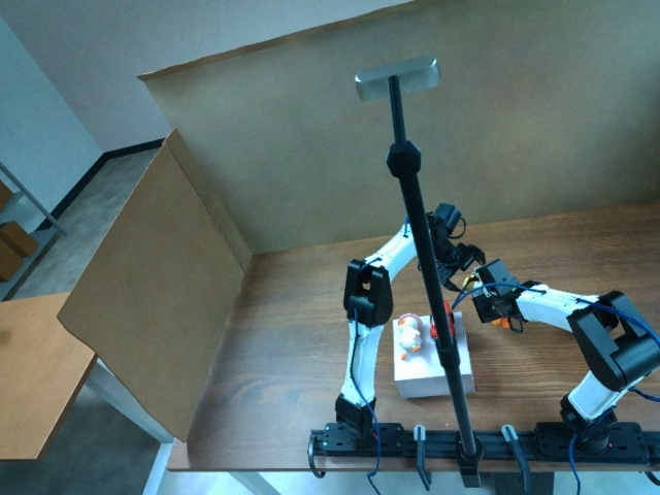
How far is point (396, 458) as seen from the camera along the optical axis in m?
1.056

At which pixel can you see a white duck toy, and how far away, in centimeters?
(408, 320), 117.3 centimeters

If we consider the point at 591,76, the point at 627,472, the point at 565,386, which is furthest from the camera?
the point at 627,472

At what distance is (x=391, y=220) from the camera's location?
159.5 centimetres

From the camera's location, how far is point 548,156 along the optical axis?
133.4 cm

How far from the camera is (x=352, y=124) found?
134.9 cm

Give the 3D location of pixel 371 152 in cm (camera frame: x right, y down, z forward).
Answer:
(13.3, -30.3, 140.8)

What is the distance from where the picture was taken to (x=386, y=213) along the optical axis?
1578mm

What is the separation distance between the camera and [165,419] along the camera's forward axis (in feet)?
3.979

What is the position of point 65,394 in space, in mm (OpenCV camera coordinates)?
(-942, 523, 1576)

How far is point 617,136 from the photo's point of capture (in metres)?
1.263

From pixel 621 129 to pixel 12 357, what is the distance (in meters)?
2.340

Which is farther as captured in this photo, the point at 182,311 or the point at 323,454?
the point at 182,311

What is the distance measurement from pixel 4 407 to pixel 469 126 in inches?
74.35

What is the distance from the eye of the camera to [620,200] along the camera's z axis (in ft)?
4.624

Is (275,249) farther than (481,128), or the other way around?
(275,249)

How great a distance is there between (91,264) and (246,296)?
673 mm

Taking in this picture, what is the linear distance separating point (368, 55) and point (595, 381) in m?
0.936
